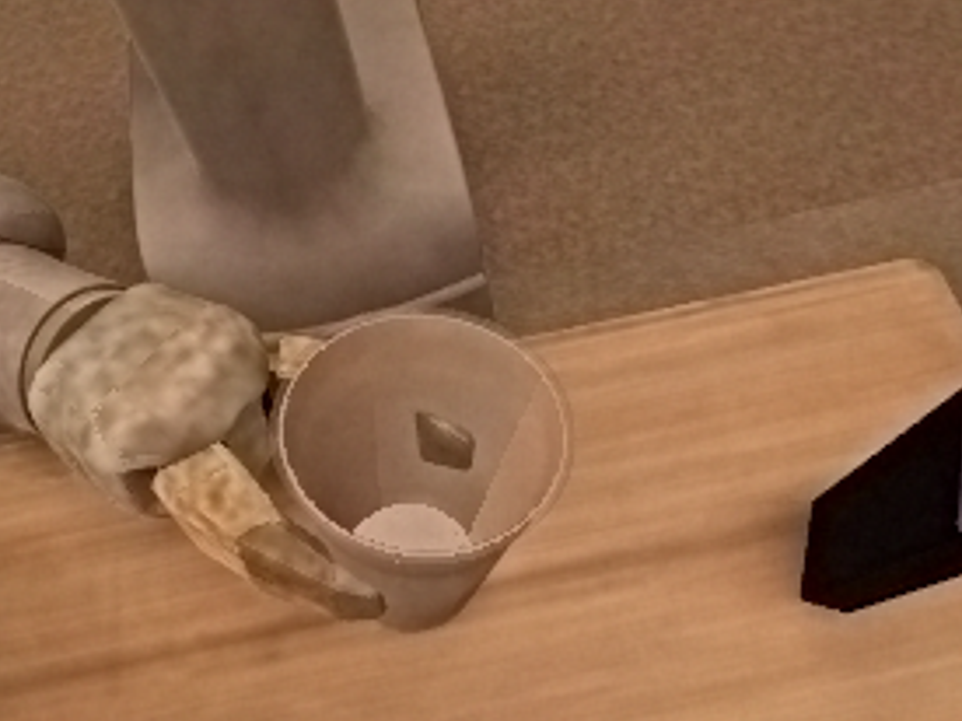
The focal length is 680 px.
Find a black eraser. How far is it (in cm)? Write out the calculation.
Pixel: (876, 523)
Edge pixels: (899, 437), (946, 580)
Size in the image = √((946 − 899)² + (580 − 437)²) = 151 px
Physical size ≈ 5.8 cm
Distance = focal length × physical size / size in the image = 680 × 5.8 / 151 = 26.1 cm
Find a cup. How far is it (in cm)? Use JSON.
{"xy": [390, 526], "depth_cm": 32.2}
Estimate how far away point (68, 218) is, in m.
1.087
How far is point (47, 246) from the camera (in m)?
0.329
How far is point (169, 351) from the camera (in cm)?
26.8
